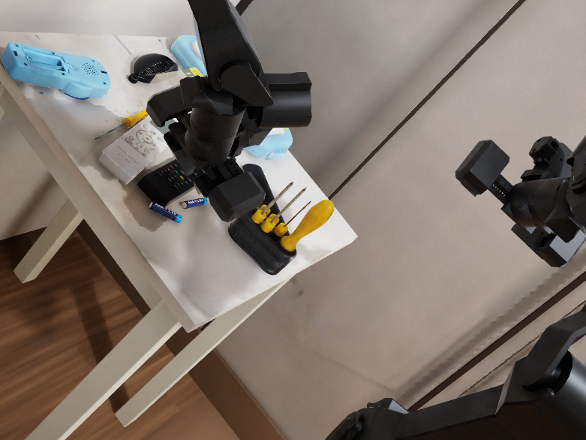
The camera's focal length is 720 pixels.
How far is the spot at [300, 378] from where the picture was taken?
5.5 ft
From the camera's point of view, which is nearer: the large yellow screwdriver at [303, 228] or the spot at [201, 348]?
the large yellow screwdriver at [303, 228]
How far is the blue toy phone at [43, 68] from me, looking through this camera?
3.1 ft
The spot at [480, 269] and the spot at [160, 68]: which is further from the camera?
the spot at [480, 269]
